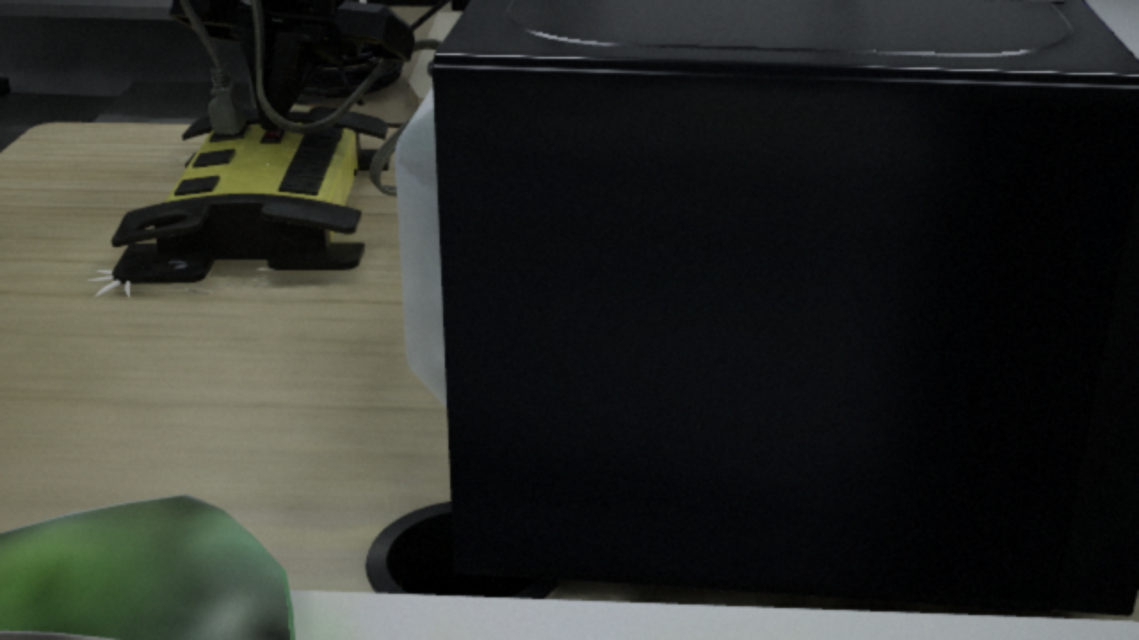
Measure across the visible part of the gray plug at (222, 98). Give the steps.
Physical size ≈ 5.2 cm
Opposite edges: (214, 66), (231, 133)
Apparent size = sqrt((231 - 214)^2 + (133 - 66)^2) = 69 px
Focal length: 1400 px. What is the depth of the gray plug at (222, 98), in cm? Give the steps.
Distance = focal length * physical size / apparent size = 1400 * 5.2 / 69 = 105.5 cm
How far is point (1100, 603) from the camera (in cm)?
59.3
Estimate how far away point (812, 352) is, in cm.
55.5
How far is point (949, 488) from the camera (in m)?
0.576
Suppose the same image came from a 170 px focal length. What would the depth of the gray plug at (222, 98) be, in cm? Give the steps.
Distance = focal length * physical size / apparent size = 170 * 5.2 / 69 = 12.8 cm
